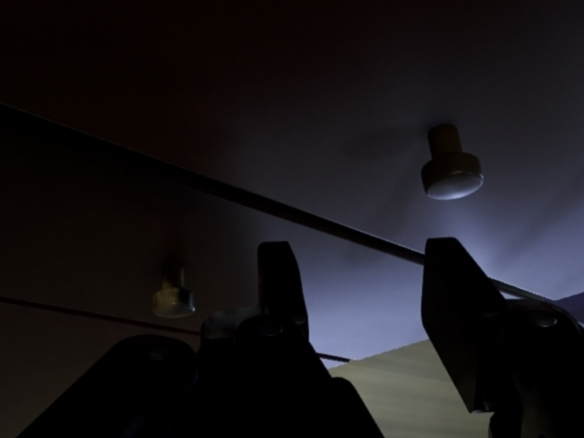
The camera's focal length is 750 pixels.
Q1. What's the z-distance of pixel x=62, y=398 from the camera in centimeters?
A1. Estimated at 10.4 centimetres.

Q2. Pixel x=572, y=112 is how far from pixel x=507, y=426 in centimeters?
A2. Close to 9.7 centimetres.

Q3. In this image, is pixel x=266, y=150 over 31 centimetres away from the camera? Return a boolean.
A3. False

